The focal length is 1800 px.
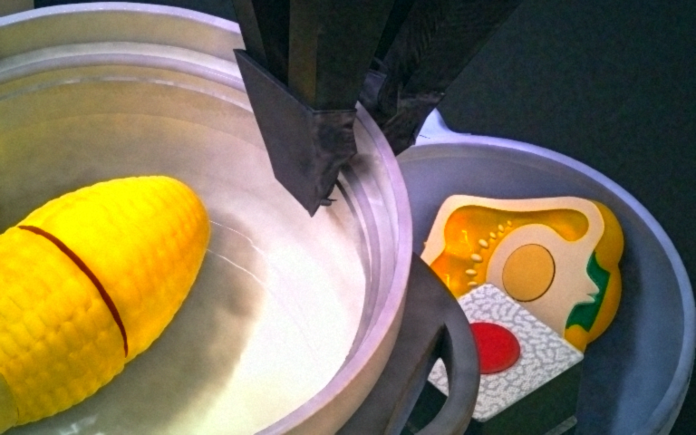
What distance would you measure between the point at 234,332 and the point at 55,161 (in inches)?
2.23

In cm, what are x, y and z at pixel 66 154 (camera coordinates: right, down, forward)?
(-6.4, -1.4, 40.7)

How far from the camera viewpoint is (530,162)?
505 mm

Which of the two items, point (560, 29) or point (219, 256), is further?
point (560, 29)

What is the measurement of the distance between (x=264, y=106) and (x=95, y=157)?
0.063 m

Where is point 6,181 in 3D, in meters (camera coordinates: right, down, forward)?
(-0.077, -0.008, 0.406)

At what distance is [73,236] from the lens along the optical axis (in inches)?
14.47

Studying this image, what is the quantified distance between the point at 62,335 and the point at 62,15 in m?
0.069

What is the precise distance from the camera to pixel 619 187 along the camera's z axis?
0.492 metres

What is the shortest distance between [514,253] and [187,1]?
18.6 centimetres

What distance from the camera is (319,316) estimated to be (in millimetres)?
402

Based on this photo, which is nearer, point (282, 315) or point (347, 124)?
point (347, 124)

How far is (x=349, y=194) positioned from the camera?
0.371 m

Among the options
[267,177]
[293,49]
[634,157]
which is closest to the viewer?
[293,49]

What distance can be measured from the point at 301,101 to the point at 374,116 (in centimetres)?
2.4

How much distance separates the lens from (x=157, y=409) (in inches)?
15.17

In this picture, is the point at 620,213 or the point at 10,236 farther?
the point at 620,213

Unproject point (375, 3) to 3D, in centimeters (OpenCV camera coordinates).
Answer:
(0.5, -3.9, 33.2)

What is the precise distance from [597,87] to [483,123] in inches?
1.65

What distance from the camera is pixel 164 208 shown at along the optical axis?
380mm

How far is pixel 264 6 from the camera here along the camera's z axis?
1.157 feet

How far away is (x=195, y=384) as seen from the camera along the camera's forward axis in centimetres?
39.0

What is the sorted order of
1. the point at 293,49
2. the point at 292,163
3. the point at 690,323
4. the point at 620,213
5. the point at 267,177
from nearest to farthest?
the point at 293,49, the point at 292,163, the point at 267,177, the point at 690,323, the point at 620,213
